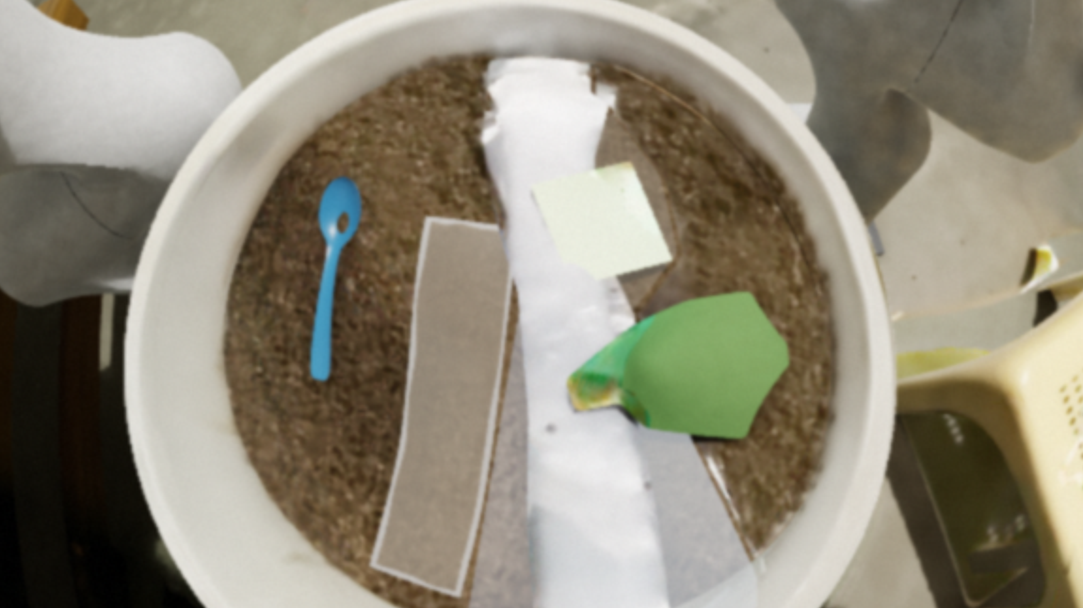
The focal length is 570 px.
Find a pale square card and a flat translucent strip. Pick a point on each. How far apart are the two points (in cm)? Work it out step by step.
Pale square card: at (594, 206), depth ≈ 23.8 cm
Flat translucent strip: at (458, 255), depth ≈ 23.8 cm
Difference in the image plane ≈ 6.1 cm
Depth difference = 23.8 − 23.8 = 0.0 cm
Distance = √(difference in the image plane² + depth difference²) = √(6.1² + 0.0²) = 6.1 cm
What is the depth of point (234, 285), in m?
0.239
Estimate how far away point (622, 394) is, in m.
0.211
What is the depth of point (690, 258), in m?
0.240
